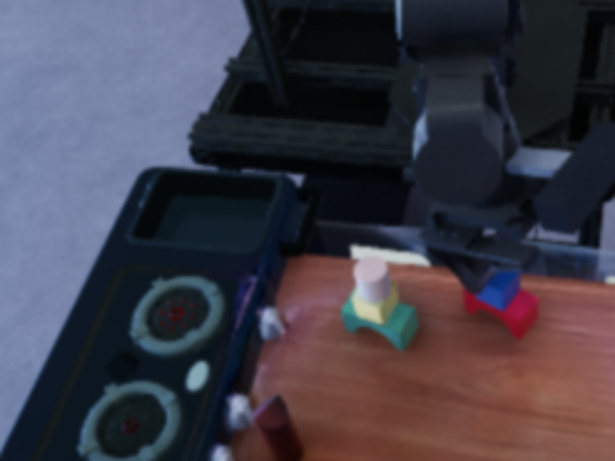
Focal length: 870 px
Q: Distance of the red arch at pixel <519, 315> from the lens, in centimeters? Round it. Reply in plain English.
A: Depth: 74 centimeters.
Q: Distance of the green arch at pixel <402, 315> from the lens, in centimeters? Round it. Reply in plain English.
A: Depth: 76 centimeters.
Q: Distance of the dark red cylinder at pixel <285, 452> from the lens, in centimeters? Round it. Reply in plain English.
A: Depth: 70 centimeters.
Q: Distance of pixel <202, 332> from the lens, in centimeters? Round it. Reply in plain English.
A: Depth: 77 centimeters.
Q: Distance of pixel <399, 205> from the lens, in centimeters? Round it. Reply in plain English.
A: Depth: 118 centimeters.
Q: Distance of pixel <140, 375> from the lens, in centimeters? Round it. Reply in plain English.
A: Depth: 77 centimeters.
Q: For pixel <148, 432> and pixel <509, 31>, how much farther from the camera is the first, in centimeters? Round it. Reply in plain English.
A: 16 centimeters.
Q: Give me the range from the camera to pixel <464, 203>. I need it in centimeters. Round it. Reply in plain English.
A: 56 centimeters.
